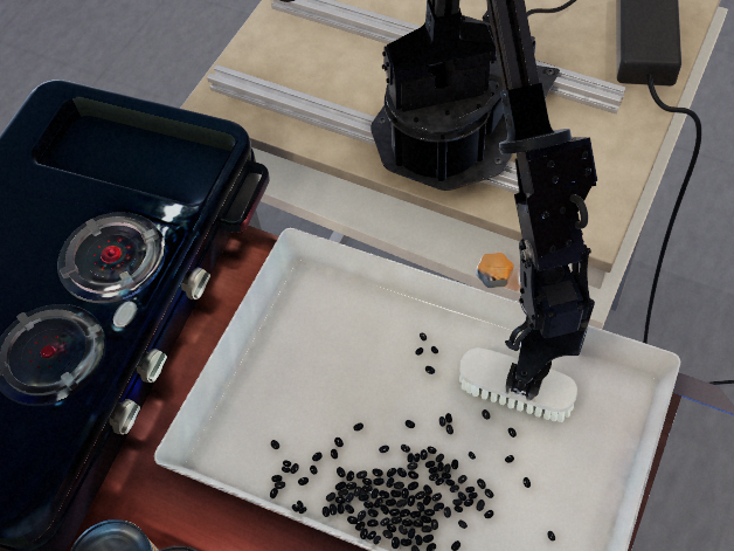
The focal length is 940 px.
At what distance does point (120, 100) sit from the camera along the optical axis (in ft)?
3.133

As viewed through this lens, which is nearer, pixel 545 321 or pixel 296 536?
pixel 545 321

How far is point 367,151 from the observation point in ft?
3.240

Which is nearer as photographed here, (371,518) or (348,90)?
(371,518)

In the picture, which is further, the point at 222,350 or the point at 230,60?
the point at 230,60

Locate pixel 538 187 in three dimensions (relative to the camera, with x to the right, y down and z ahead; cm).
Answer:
(11.6, -5.9, 63.2)

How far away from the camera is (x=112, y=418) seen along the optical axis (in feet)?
2.603

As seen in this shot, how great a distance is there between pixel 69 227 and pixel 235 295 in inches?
6.45

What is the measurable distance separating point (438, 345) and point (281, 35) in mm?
443

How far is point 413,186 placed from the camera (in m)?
0.959

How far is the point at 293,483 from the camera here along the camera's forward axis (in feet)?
2.609

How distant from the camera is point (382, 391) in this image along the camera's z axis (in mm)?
835

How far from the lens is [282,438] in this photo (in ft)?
2.683

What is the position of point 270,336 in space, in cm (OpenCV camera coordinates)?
(-8.9, 5.6, 87.1)

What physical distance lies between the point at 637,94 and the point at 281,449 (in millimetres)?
539

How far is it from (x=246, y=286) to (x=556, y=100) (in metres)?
0.392

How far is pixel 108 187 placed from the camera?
89.6 cm

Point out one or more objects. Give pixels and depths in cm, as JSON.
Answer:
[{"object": "white tray", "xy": [281, 344], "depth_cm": 86.6}, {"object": "dark navy stove", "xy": [75, 335], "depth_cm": 81.3}]
